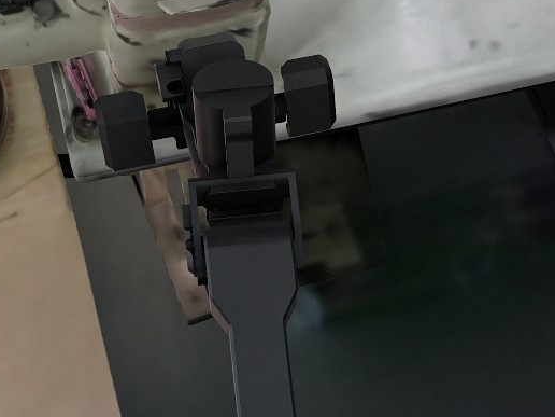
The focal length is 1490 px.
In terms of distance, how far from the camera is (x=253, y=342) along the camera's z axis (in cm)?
101.4

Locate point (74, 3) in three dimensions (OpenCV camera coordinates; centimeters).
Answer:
(-18.8, -19.0, 138.4)

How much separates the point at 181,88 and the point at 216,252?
0.150 metres

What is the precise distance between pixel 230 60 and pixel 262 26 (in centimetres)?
35.7

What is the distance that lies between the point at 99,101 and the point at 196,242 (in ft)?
0.586

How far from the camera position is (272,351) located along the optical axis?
101.3cm

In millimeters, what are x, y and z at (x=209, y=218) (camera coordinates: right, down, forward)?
(-50, 7, 1088)

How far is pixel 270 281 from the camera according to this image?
102.1cm

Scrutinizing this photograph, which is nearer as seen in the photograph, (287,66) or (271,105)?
(271,105)

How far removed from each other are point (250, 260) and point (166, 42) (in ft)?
1.376

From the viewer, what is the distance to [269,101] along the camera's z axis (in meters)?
1.031

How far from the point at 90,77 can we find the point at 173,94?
0.442 meters

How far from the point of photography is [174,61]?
1.101 metres

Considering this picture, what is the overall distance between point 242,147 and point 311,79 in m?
0.153

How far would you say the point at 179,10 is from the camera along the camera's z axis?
4.241 feet

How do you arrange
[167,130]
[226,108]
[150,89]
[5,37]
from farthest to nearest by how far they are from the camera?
[150,89], [5,37], [167,130], [226,108]

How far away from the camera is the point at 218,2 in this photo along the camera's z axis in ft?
4.251

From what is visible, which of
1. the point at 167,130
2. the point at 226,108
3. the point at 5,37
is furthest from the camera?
the point at 5,37

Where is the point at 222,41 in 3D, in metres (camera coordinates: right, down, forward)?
(-0.041, -0.123, 1.105)

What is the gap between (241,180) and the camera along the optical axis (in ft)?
3.429

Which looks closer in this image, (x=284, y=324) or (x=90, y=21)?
(x=284, y=324)

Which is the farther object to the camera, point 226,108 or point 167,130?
point 167,130

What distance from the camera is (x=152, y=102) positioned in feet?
4.955
